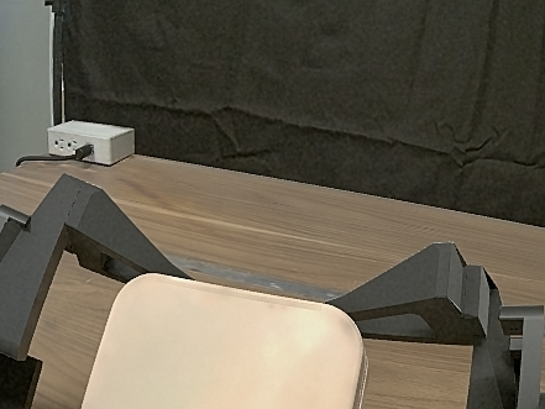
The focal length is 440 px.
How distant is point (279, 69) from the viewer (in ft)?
2.273

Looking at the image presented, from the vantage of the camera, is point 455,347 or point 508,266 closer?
point 455,347

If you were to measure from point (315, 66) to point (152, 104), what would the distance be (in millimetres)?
301

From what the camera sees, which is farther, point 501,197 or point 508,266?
point 501,197

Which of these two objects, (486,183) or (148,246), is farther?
(486,183)

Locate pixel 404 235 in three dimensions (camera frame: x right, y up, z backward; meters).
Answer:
(0.161, -0.038, -0.517)

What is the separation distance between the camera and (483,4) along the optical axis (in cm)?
59.0

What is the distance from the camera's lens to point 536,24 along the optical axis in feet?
1.880

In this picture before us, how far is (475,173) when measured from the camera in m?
0.660

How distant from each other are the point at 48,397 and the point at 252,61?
0.580 meters

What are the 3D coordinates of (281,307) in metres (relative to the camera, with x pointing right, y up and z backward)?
(0.003, -0.035, -0.146)

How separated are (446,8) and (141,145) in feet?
1.934

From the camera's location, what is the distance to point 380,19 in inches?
26.29

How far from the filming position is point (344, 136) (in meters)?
0.705

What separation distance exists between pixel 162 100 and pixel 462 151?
0.523 metres

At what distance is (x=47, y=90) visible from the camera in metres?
1.559

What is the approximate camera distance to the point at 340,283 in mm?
414
